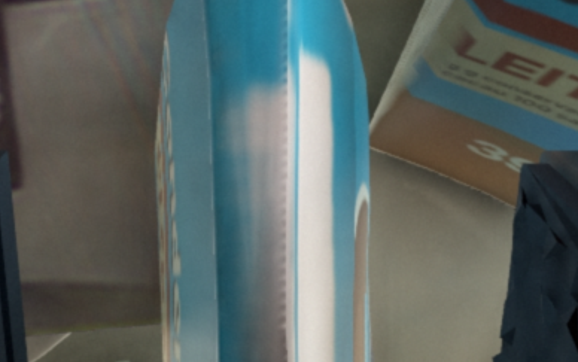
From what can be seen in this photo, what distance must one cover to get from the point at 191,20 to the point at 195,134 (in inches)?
0.53

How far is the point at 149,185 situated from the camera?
17.3cm

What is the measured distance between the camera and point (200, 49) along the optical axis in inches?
3.73

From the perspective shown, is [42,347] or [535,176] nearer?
[535,176]

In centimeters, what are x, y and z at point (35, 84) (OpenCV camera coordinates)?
(-5.3, -2.0, 17.6)

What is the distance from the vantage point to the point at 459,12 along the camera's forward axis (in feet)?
0.48

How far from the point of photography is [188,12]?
100 mm

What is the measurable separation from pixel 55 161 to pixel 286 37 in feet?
0.35

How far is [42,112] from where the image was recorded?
6.88 inches

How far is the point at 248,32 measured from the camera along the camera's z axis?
0.248 ft

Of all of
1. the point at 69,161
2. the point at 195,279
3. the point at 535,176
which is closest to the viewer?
the point at 535,176

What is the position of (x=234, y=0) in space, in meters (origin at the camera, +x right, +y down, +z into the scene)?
(-0.005, -0.016, 0.076)

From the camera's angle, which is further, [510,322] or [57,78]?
[57,78]

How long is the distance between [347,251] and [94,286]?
7.7cm

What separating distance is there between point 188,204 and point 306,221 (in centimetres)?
1.9

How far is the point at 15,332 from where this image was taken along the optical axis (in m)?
0.07

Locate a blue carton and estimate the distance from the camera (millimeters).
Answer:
(282, 61), 76 millimeters

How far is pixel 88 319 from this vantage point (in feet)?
0.55
